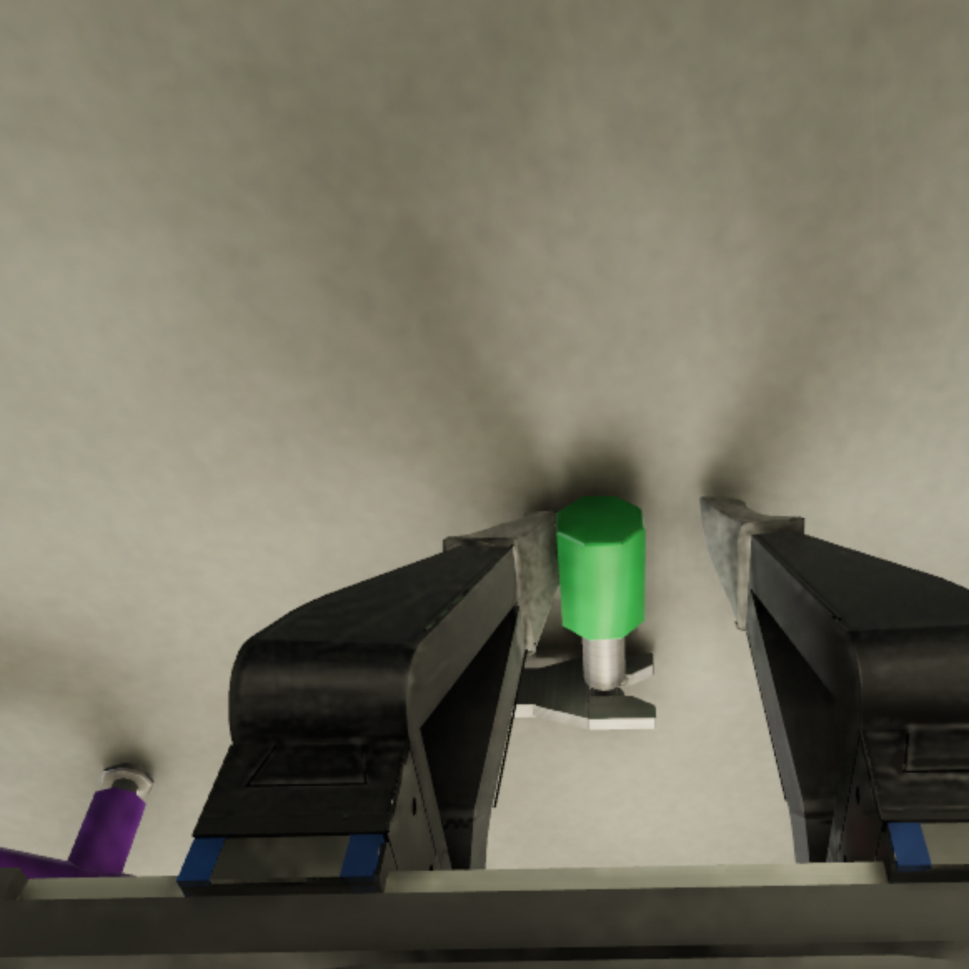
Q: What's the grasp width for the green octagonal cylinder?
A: ~1.5 centimeters
